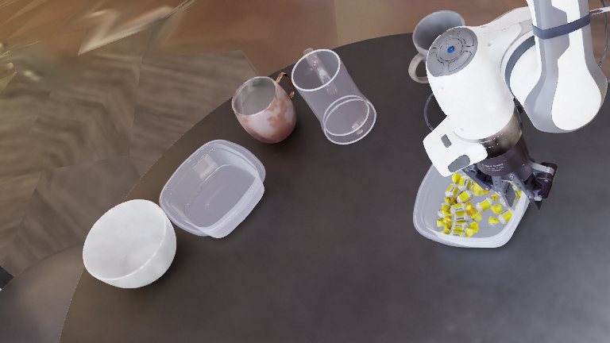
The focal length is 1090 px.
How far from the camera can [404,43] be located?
6.354 feet

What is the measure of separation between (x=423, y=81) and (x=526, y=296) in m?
0.430

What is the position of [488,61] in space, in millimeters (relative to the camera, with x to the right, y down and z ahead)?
(224, -134, 1325)

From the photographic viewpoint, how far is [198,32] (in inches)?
133.59

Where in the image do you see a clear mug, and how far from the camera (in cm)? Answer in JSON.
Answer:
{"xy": [333, 107], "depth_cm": 178.7}

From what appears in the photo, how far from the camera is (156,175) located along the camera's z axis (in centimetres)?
200.7

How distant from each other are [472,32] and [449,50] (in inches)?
1.37

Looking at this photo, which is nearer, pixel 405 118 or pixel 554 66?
pixel 554 66

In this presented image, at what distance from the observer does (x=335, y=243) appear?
68.86 inches

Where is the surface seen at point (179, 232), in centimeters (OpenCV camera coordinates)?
(-21.9, 10.6, 190.3)

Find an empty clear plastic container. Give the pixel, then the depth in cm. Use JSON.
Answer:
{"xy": [215, 194], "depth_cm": 191.6}

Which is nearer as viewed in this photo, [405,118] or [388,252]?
[388,252]

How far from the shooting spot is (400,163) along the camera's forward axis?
1.787 meters

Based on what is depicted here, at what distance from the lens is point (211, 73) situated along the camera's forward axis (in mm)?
3260

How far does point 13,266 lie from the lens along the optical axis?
3.134m

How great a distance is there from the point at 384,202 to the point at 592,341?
16.65 inches

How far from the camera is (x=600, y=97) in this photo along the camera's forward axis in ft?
4.241

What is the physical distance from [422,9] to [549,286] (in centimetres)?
162.6

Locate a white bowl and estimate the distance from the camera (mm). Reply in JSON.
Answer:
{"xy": [132, 252], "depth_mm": 1910}

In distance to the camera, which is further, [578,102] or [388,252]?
[388,252]
